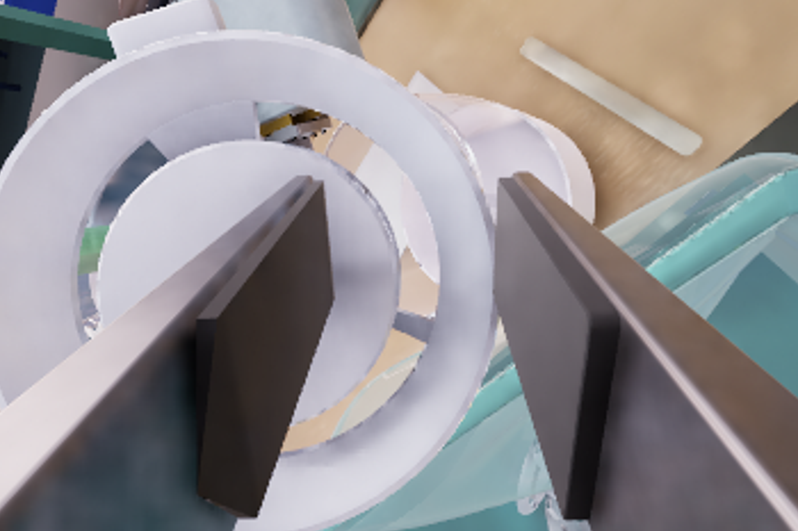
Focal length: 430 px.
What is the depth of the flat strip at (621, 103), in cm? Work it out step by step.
Actual span ≈ 15.9 cm
Opposite edges: (524, 45), (694, 147)
Apparent span = √((694 − 524)² + (147 − 45)²) = 198 px
Distance from the camera = focal length × actual span / apparent span = 430 × 15.9 / 198 = 34.5 cm
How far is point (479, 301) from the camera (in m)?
0.10
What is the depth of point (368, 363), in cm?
10.2
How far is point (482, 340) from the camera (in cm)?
10.2
